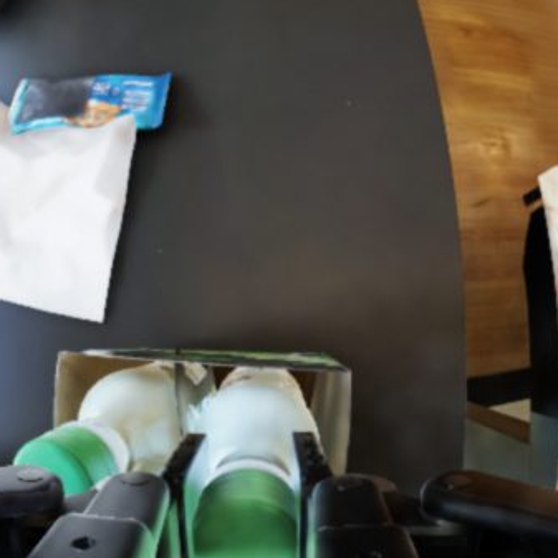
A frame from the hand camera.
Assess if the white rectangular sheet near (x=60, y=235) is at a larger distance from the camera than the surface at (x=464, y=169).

nope

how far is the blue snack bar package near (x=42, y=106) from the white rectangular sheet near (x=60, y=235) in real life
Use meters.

about 0.101 m

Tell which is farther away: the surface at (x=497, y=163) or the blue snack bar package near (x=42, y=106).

the surface at (x=497, y=163)

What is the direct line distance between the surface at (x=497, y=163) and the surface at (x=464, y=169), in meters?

about 0.115 m

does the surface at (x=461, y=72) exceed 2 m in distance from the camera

nope

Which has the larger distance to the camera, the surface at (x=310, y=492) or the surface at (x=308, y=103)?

the surface at (x=308, y=103)

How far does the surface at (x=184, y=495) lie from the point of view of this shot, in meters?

about 0.074 m

